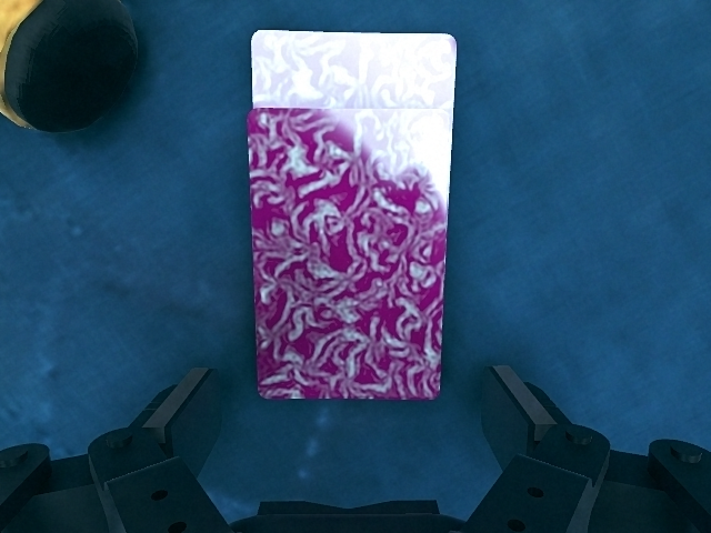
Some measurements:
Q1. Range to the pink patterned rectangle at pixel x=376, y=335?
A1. 145 millimeters

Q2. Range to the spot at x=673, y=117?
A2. 137 millimeters

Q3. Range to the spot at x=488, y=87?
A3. 135 millimeters

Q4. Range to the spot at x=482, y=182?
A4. 140 millimeters

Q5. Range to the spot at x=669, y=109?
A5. 136 millimeters

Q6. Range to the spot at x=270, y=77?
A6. 132 millimeters

